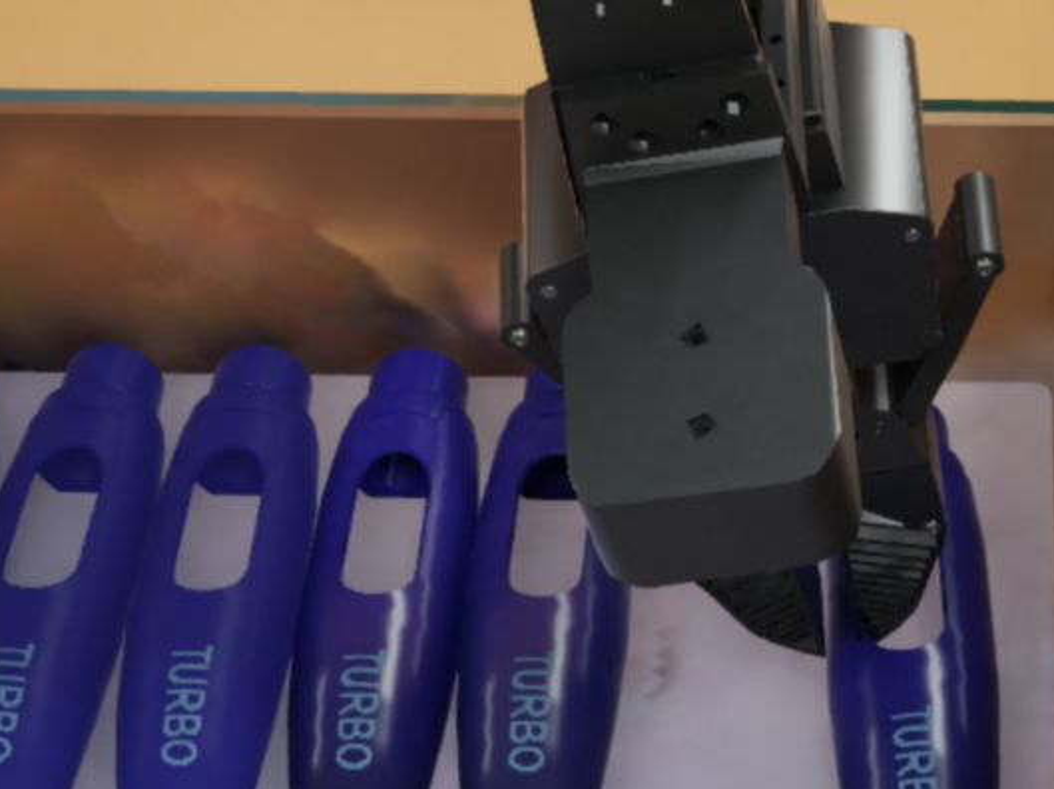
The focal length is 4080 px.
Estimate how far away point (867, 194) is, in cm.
79.2
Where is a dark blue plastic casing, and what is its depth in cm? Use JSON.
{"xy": [102, 423], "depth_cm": 97.4}
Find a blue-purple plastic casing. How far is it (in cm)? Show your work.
Position in the image: (905, 702)
Opposite edges: (827, 694), (997, 677)
Size in pixels = √((997 − 827)² + (694 − 677)²) = 171 px
True size ≈ 3.8 cm
Distance = focal length × true size ÷ size in pixels = 4080 × 3.8 ÷ 171 = 90.7 cm
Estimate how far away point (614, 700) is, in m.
0.920
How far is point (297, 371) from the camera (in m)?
0.999
